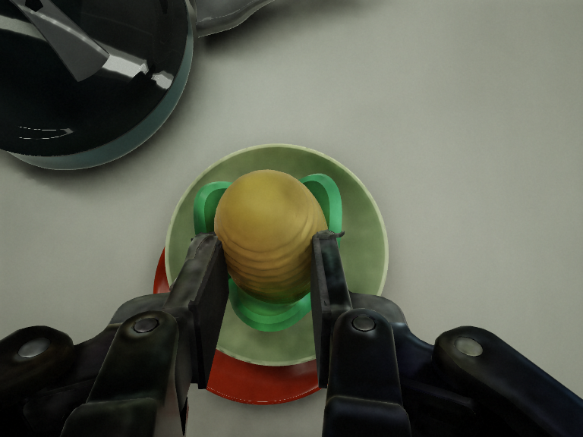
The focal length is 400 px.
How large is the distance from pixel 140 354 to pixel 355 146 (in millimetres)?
150

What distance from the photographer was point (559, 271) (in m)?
0.187

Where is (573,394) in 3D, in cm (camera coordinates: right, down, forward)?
(4.4, 2.8, 6.2)

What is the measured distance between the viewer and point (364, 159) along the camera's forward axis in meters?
0.194

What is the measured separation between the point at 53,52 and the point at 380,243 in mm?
154

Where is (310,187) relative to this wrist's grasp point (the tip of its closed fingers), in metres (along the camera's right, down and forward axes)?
(0.013, -0.025, 0.008)

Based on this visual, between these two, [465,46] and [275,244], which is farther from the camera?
[465,46]

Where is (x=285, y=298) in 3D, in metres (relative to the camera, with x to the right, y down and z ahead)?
(-0.002, 0.027, 0.131)

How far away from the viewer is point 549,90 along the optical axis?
7.80 inches

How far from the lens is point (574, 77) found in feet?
0.653

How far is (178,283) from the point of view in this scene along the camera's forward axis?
3.69 inches

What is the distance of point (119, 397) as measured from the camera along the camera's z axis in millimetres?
61

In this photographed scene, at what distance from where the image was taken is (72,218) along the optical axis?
7.53 inches

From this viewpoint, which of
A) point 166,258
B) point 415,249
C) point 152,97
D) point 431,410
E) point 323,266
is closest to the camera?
point 431,410

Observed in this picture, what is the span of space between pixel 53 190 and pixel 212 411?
130 millimetres

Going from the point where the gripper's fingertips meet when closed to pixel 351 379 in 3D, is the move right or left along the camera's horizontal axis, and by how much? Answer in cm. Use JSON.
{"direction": "right", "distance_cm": 1.7}

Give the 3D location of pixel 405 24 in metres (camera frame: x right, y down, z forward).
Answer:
(0.059, -0.100, 0.203)

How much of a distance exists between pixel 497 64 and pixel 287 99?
0.108 meters

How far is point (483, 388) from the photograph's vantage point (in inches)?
2.55

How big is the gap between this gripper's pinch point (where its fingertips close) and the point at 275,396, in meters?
0.076

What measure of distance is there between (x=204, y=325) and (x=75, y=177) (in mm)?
140

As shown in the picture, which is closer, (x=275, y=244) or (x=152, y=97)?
(x=275, y=244)

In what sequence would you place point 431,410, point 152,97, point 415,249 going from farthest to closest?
1. point 415,249
2. point 152,97
3. point 431,410

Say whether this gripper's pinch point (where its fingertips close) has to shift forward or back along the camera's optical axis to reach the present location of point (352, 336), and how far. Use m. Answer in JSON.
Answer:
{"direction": "back", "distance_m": 0.049}

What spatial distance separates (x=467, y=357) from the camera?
70 millimetres

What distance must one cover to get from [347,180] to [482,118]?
0.091 meters

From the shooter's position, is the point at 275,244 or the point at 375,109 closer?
the point at 275,244
